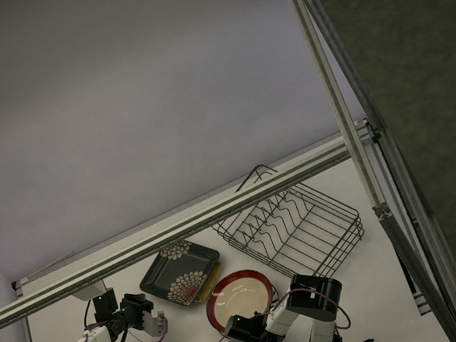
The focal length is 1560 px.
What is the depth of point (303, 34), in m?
3.46
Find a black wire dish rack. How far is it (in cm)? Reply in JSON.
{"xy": [358, 231], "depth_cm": 433.1}
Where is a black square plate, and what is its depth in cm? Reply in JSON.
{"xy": [184, 268], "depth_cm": 452.2}
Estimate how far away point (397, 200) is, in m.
4.47
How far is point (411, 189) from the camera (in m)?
4.55
